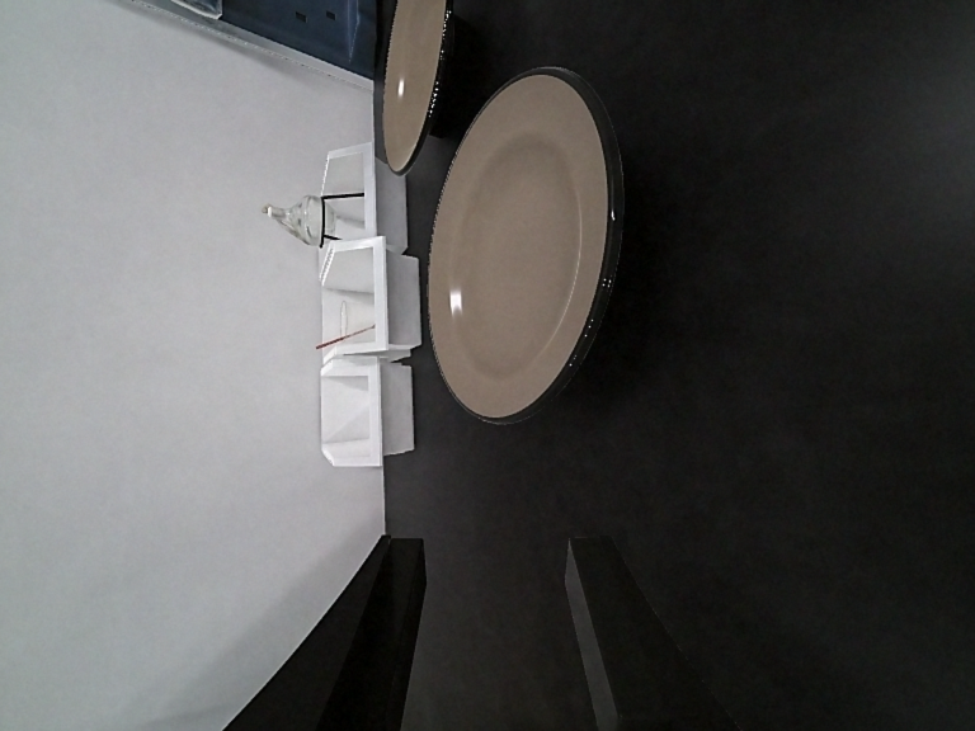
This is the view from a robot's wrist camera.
Where does the beige circular plate located at (522, 183) lie vertically with respect to the gripper's line of approach, according to the wrist camera? Give it in inches.
Answer:
5.5 in up
Operator question: how far should I jog the arm left/right and up/down to center on the point at (881, 121)? Give it in inches.
Answer:
5.3 in right, 5.4 in up
What is the separation between the fingertips and the point at (937, 197)? Give it in inches.
Answer:
7.2 in
What offset, measured in the gripper's frame, separates the fingertips from the point at (780, 94)? Give it in inches.
Answer:
4.7 in right, 6.1 in up, 3.5 in forward
